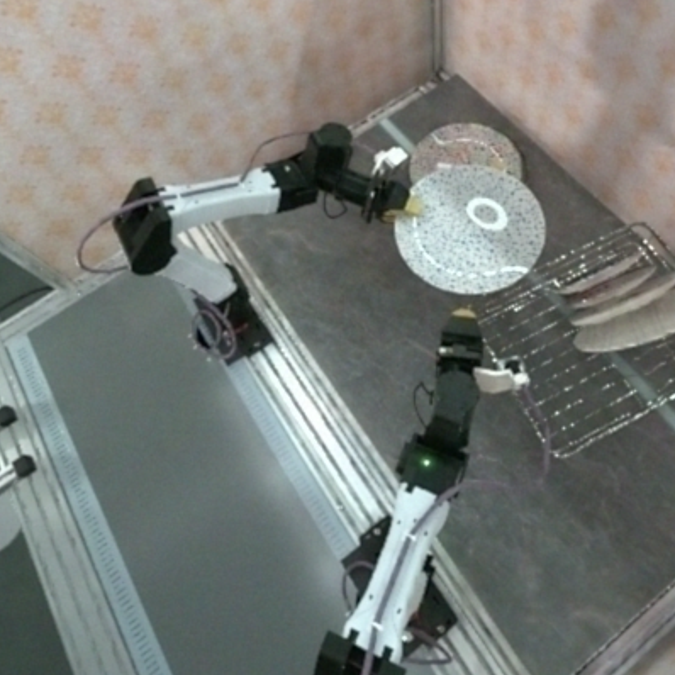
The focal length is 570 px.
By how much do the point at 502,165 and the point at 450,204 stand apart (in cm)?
36.1

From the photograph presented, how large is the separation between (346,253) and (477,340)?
514 mm

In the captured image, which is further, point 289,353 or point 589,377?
point 289,353

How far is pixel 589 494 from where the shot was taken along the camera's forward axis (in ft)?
3.364

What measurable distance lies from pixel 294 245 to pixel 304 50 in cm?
42.3

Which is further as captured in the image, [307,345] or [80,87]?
[307,345]

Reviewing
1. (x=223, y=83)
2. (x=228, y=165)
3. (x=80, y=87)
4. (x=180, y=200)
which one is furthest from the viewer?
(x=228, y=165)

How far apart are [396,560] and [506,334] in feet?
1.936

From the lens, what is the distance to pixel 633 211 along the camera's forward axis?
112.6cm

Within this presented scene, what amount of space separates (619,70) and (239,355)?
2.973ft

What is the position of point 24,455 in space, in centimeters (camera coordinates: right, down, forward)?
(-60.3, 21.9, 120.7)

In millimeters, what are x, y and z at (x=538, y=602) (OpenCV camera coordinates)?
(336, 431, 991)

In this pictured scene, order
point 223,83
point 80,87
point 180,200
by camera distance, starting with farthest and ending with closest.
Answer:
point 223,83 → point 80,87 → point 180,200

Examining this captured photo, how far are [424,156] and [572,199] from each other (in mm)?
347

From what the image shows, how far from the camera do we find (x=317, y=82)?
126.0 centimetres

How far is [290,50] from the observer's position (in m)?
1.145

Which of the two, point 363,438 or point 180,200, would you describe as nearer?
point 180,200

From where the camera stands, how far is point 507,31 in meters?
1.107

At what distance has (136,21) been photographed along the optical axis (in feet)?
3.053

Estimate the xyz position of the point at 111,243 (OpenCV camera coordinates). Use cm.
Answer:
(-51.3, -22.2, 133.3)

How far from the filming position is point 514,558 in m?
1.017

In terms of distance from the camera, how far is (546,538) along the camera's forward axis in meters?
1.017

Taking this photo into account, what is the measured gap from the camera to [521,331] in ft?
3.730
